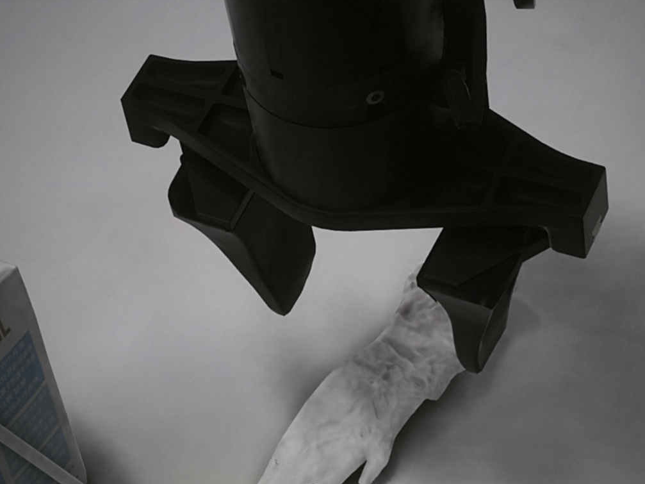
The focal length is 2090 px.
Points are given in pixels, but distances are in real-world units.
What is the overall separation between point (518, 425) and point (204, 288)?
129mm

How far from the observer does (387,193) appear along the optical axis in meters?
0.573

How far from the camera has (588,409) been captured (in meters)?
0.690

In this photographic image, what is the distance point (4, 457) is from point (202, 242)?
149 millimetres

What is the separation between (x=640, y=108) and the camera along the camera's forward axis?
2.575ft

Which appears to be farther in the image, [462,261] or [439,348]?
[439,348]

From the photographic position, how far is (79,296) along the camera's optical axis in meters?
0.751

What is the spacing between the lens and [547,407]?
0.693 meters

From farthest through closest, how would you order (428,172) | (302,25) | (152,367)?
(152,367)
(428,172)
(302,25)

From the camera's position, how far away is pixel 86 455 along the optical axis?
2.299 feet

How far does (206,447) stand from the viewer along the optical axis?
69.7 cm

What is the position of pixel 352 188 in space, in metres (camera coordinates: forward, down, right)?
(0.569, -0.015, 0.008)

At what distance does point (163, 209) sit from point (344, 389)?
0.430 feet

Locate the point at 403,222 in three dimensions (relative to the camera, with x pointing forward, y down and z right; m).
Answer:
(0.577, -0.005, 0.022)

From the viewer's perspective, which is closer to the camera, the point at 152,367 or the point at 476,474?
the point at 476,474

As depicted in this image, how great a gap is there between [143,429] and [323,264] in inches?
3.65

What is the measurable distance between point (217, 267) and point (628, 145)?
158 millimetres

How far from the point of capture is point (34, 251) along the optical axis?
76.9 cm

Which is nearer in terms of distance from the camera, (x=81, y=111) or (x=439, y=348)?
(x=439, y=348)

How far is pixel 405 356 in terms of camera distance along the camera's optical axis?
0.691 metres

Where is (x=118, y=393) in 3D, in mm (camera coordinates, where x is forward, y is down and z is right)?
(718, 52, -70)

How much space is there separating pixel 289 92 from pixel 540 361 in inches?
7.81

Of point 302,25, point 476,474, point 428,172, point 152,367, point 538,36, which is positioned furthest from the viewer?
point 538,36
